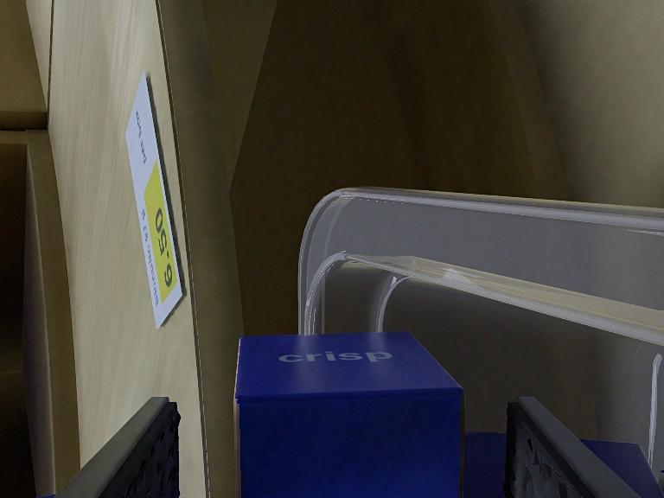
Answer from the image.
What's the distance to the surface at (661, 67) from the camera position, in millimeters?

roughly 240 mm

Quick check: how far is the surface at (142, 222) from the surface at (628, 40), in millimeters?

roughly 178 mm

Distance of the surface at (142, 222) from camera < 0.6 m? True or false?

true

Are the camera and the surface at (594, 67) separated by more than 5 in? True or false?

true

